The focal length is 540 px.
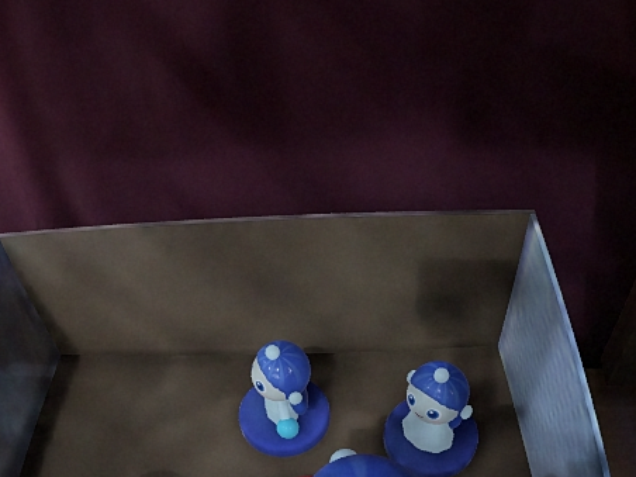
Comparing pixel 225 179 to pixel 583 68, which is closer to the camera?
pixel 583 68

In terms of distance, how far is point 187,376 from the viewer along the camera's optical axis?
28.0 cm

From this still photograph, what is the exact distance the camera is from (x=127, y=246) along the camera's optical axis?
0.24 meters

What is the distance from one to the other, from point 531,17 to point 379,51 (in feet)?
0.22

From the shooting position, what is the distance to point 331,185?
11.02 inches

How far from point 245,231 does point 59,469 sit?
0.15 metres

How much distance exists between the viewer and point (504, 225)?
23.1cm

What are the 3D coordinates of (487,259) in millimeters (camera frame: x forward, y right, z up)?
(244, 79, -9)

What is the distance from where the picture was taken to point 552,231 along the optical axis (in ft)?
0.85

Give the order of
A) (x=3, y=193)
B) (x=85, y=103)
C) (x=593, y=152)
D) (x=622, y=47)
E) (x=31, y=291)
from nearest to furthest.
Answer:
1. (x=622, y=47)
2. (x=593, y=152)
3. (x=31, y=291)
4. (x=85, y=103)
5. (x=3, y=193)

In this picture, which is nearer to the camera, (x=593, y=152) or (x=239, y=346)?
(x=593, y=152)

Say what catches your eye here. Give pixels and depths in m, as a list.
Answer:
- blue hatted figurine (280, 373): 0.221 m

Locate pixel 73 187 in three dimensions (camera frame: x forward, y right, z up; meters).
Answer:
(0.334, -0.162, 0.035)

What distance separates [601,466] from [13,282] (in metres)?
0.28

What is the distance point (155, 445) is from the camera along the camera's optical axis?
9.72 inches

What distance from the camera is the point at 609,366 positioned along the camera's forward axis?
0.25 meters

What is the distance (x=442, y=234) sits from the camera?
235mm
